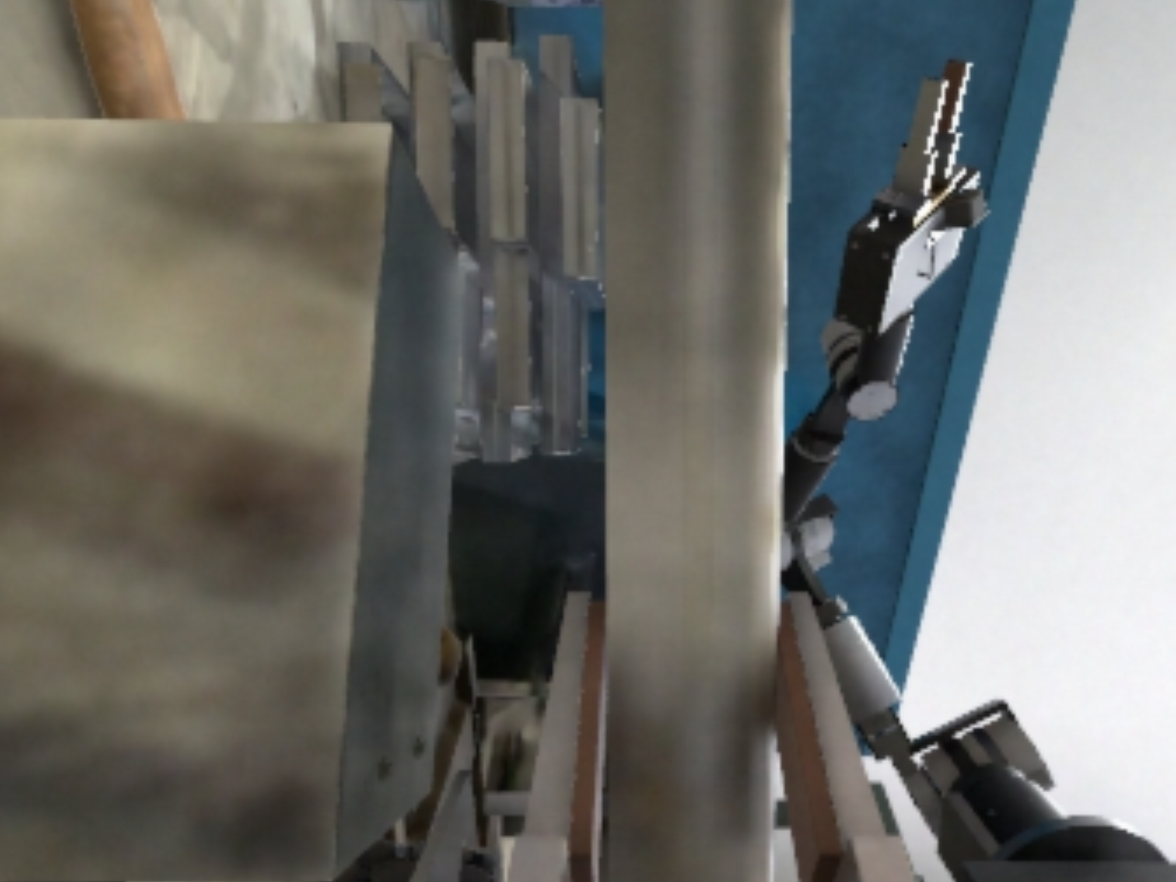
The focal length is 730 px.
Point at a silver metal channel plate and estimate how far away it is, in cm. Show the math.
Position in the image: (715, 733)
Opposite edges: (606, 539), (780, 539)
Size in pixels = 780 - 606 = 174 px
True size ≈ 2.9 cm
Distance = focal length * true size / size in pixels = 730 * 2.9 / 174 = 12.2 cm
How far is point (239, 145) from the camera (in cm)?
15.4
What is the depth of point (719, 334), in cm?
11.6
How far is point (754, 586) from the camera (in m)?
0.121
